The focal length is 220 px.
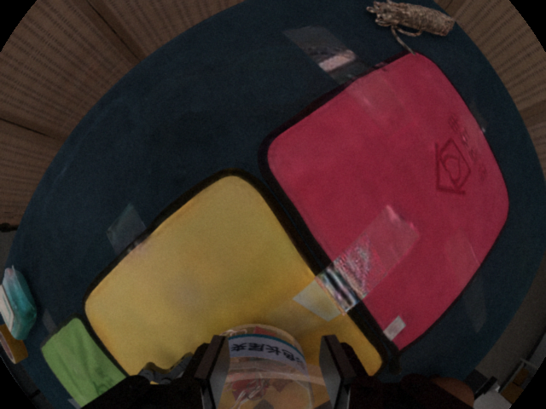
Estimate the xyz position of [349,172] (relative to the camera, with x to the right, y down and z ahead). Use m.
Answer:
(0.069, -0.029, 0.184)

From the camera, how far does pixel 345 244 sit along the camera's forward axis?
0.182m

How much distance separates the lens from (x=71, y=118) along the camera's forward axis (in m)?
0.548

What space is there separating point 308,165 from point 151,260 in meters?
0.172

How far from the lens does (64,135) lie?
0.585 meters

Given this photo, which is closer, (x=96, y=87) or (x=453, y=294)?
(x=453, y=294)

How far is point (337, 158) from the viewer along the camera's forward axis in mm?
184

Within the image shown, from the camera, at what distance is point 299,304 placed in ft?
0.589

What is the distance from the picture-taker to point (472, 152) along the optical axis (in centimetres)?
18.7

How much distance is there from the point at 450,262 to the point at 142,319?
1.142 feet

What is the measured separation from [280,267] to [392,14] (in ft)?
1.104

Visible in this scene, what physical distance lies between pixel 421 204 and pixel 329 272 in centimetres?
11.8

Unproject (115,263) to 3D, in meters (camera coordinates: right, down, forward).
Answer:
(-0.166, 0.062, 0.179)

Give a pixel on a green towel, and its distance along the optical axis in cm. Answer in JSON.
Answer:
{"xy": [72, 340], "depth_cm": 17.3}

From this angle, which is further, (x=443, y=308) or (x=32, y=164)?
(x=32, y=164)

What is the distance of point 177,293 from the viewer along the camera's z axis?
0.587 feet

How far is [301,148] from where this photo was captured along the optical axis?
0.606 ft

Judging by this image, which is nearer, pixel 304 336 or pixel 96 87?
pixel 304 336
